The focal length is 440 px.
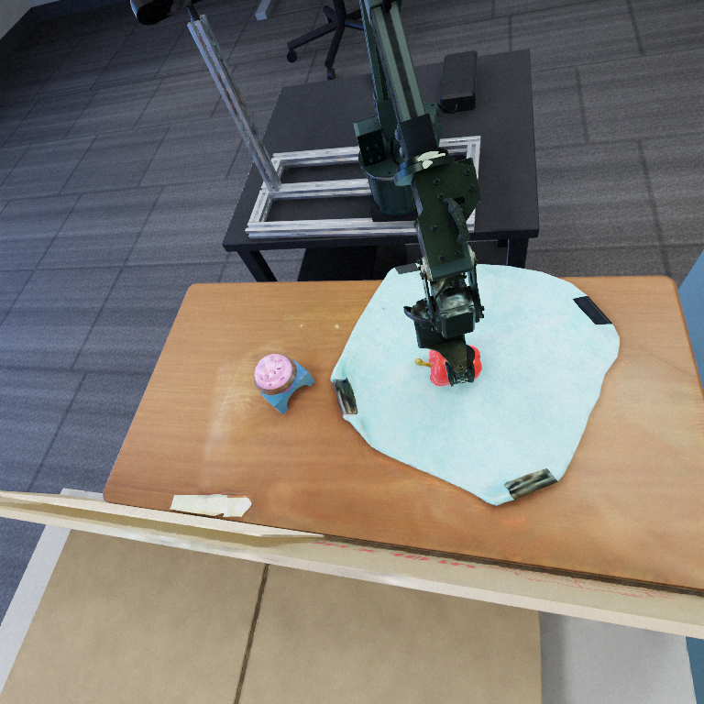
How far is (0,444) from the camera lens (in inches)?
61.73

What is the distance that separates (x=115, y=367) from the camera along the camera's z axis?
1.621 meters

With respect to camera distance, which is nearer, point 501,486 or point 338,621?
point 338,621

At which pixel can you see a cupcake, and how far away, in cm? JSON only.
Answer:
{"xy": [270, 377], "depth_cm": 50.5}

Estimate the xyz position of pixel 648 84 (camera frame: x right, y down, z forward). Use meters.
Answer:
(1.134, -1.022, 1.693)

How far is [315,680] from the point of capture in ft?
1.292

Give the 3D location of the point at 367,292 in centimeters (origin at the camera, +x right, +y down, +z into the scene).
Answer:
(2.1, -8.4, 62.7)

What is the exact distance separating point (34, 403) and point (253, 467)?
59.52 inches

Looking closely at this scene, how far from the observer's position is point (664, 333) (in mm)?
499

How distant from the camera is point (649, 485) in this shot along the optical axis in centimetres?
42.9

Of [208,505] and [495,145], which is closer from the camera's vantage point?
[208,505]

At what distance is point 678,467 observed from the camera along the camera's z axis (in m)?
0.431

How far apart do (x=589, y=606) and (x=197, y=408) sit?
491 mm

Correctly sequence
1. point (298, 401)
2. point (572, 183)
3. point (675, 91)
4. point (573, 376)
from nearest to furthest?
point (573, 376)
point (298, 401)
point (572, 183)
point (675, 91)

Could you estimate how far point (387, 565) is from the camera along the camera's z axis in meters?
0.333

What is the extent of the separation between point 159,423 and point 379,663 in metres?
0.396

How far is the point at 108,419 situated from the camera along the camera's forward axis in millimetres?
1509

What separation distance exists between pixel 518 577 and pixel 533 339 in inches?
10.74
